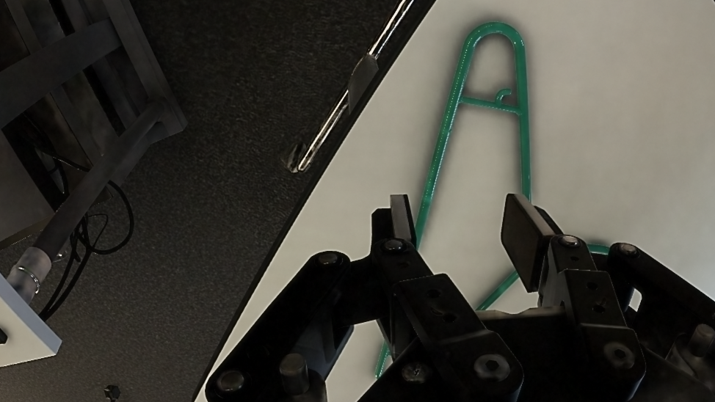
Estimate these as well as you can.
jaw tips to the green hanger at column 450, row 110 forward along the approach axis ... 15.6 cm.
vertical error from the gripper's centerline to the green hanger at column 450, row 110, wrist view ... Up by 0.7 cm.
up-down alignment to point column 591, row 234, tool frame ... Down by 11.4 cm.
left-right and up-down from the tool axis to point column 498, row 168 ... Right by 7.5 cm, down by 4.3 cm.
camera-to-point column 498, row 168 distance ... 34.2 cm.
